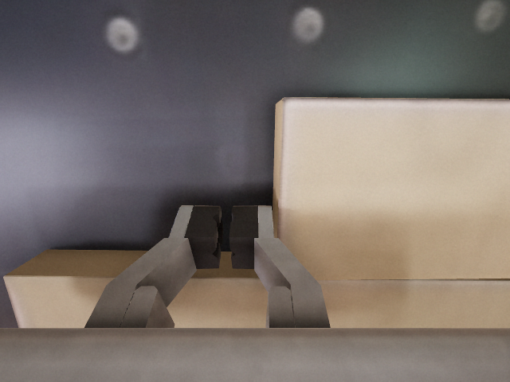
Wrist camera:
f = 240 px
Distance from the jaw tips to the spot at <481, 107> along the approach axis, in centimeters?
1.2 centimeters.
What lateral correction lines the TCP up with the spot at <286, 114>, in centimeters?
About 2.1 centimeters right.
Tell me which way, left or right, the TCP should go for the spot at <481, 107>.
Looks like right.
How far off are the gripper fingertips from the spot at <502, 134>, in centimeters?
Roughly 10.2 centimeters.
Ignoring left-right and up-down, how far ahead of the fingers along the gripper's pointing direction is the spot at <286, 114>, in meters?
0.009 meters.
